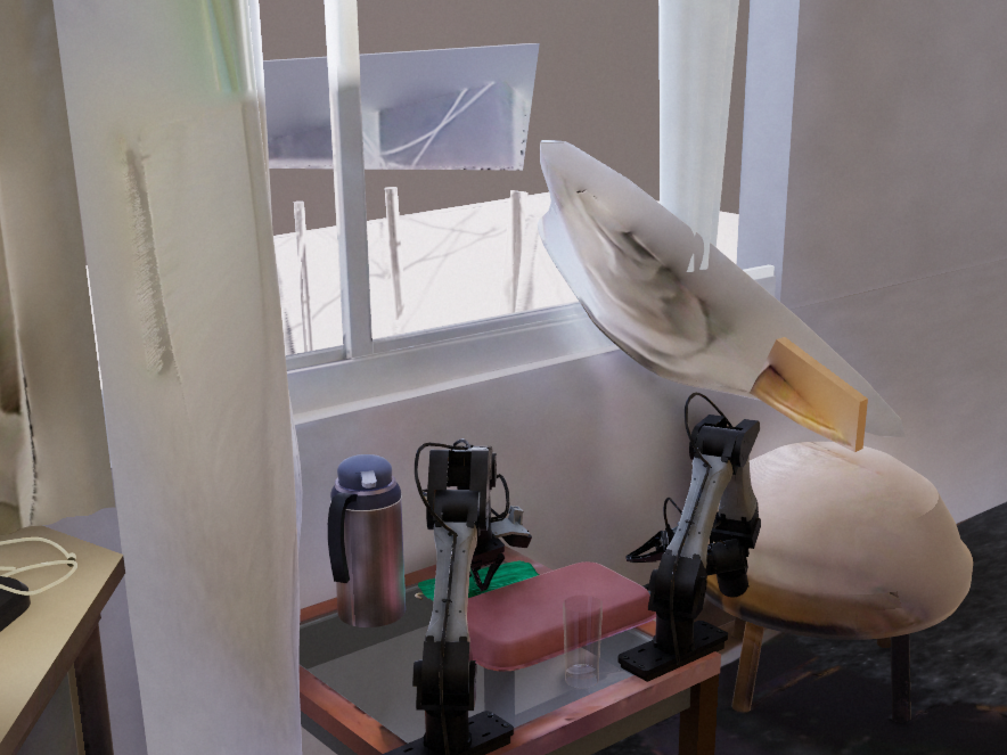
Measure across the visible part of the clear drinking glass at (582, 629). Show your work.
True span ≈ 14.9 cm
Edge pixels: (582, 594), (582, 688)
Span in the image = 688 - 594 = 94 px
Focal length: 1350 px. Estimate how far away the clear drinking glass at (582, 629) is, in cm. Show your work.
Depth = focal length · true span / span in the image = 1350 · 14.9 / 94 = 214.0 cm
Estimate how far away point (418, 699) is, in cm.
191.5
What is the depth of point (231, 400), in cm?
188.8
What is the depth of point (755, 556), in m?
2.70
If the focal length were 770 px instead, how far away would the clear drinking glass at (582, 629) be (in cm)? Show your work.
Depth = focal length · true span / span in the image = 770 · 14.9 / 94 = 122.1 cm
